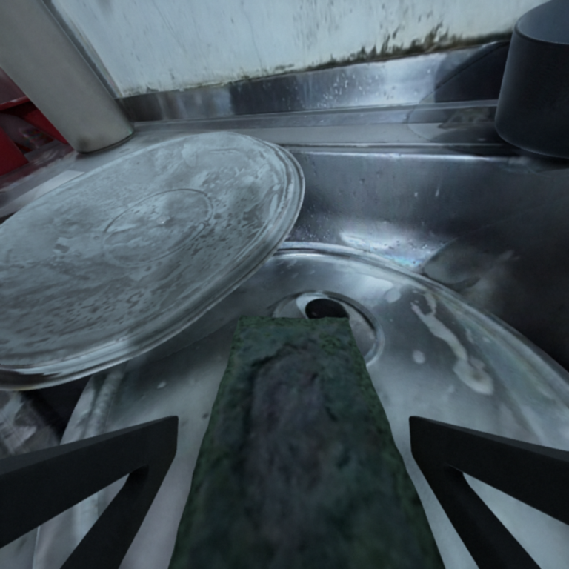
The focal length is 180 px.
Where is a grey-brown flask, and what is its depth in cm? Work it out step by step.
Location: (58, 61)
Endpoints: (26, 96), (82, 56)
Size in the image = sqrt((82 - 26)^2 + (96 - 56)^2) = 69 px
Real size: about 10.5 cm
Depth = focal length * real size / size in the image = 180 * 10.5 / 69 = 27.4 cm
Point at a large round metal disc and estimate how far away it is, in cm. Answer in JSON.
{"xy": [101, 289], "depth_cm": 15.0}
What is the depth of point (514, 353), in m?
0.133
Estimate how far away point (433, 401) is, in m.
0.098
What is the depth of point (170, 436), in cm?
6.4
